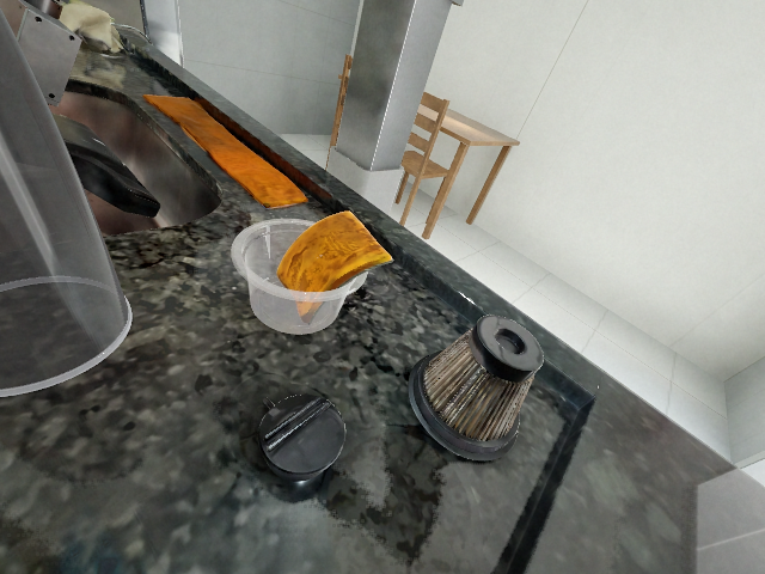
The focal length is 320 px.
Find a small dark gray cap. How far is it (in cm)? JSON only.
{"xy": [307, 451], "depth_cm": 18.4}
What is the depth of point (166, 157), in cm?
51.9
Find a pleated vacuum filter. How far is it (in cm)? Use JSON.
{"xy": [496, 368], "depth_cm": 20.9}
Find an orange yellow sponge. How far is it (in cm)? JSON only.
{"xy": [334, 254], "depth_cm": 26.8}
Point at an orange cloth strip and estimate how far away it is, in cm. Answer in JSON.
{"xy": [246, 168], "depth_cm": 47.2}
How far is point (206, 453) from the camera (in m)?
0.189
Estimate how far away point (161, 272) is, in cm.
28.4
